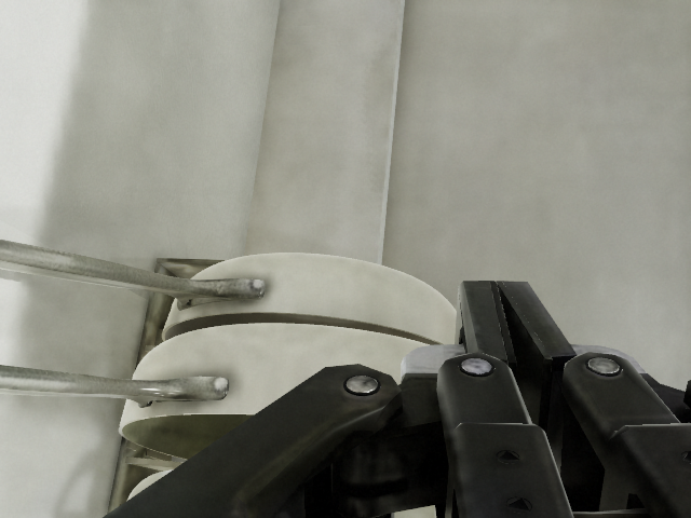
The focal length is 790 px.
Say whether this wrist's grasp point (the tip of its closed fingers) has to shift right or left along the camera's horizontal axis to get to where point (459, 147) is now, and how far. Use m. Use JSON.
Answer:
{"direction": "right", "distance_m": 0.096}

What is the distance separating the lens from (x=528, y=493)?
8.9cm

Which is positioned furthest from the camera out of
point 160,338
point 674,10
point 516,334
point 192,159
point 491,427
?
point 674,10

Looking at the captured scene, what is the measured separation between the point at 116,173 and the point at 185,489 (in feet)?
1.821

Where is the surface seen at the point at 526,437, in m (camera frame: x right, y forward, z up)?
(0.023, 0.100, -0.023)

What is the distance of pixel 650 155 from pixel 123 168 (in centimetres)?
53.2

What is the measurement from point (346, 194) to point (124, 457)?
0.375 meters

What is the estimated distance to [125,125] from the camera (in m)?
0.632

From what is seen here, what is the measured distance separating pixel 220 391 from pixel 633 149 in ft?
1.784

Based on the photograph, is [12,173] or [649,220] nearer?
[12,173]

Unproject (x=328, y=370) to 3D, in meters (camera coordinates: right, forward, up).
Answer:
(-0.003, 0.124, -0.018)

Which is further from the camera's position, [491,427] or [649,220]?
[649,220]

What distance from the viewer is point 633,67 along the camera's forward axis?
0.855 meters

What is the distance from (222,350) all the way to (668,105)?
0.575 meters

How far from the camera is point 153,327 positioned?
0.672 meters

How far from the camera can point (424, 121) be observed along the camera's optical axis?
89.6cm

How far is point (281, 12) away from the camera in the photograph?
0.966m

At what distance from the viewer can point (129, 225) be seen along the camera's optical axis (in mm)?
639

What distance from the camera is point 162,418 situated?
0.677 m

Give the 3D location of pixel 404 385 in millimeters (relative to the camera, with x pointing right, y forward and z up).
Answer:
(10, 131, -21)

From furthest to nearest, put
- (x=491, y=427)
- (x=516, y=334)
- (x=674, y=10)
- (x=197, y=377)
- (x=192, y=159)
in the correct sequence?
(x=674, y=10), (x=192, y=159), (x=197, y=377), (x=516, y=334), (x=491, y=427)

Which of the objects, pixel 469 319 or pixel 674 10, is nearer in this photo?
pixel 469 319

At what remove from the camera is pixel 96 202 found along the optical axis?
59.4 cm

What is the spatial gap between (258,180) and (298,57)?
0.530 ft

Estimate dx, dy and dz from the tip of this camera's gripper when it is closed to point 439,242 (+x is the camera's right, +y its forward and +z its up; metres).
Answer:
(0.070, 0.676, 0.032)

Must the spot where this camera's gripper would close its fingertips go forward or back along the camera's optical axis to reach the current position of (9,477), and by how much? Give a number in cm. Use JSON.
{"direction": "forward", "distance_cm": 33.3}

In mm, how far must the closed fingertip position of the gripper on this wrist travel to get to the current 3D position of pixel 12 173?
416
